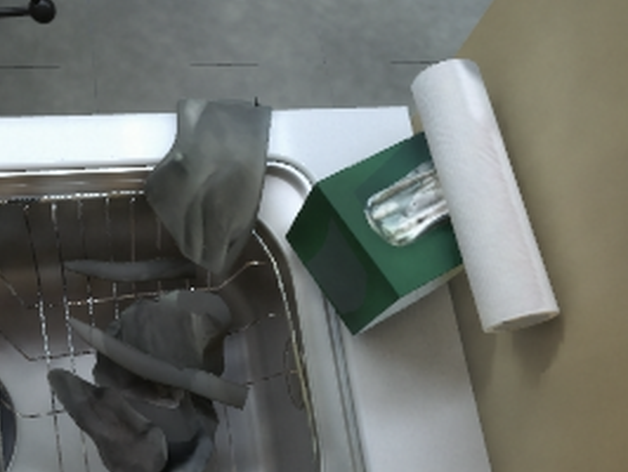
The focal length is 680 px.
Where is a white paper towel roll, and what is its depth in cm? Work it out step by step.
Location: (482, 189)
Edges: (436, 64), (523, 327)
Apparent size = √((523 − 436)² + (327 − 64)²) = 277 px
Real size ≈ 22.1 cm
Depth = focal length × real size / apparent size = 680 × 22.1 / 277 = 54.3 cm
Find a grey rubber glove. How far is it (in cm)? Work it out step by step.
Location: (213, 154)
Edges: (148, 173), (246, 242)
Apparent size = √((246 − 148)² + (242 − 173)²) = 120 px
Real size ≈ 11.8 cm
Depth = focal length × real size / apparent size = 680 × 11.8 / 120 = 66.9 cm
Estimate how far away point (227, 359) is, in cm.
82.3
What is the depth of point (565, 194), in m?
0.505
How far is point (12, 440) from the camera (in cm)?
77.2
